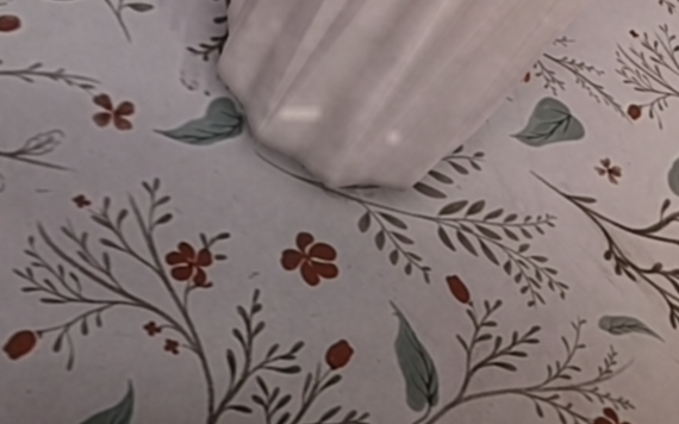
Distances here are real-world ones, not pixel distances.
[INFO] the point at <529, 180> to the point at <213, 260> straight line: 12.3 cm
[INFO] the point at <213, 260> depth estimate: 28.0 cm
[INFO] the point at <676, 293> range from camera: 35.3 cm
